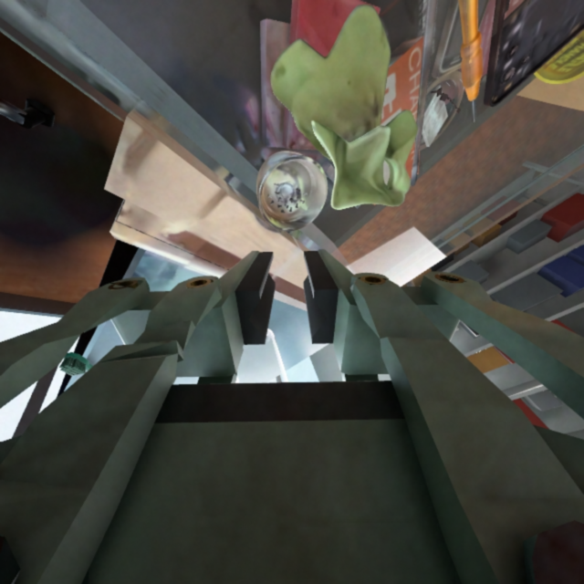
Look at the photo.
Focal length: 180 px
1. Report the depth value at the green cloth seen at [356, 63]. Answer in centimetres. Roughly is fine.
10 centimetres
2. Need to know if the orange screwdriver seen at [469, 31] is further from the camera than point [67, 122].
No
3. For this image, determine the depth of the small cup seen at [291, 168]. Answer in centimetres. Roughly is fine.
13 centimetres
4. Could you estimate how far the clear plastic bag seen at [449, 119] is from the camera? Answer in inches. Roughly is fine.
6 inches
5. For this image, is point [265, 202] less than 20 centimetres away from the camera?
Yes
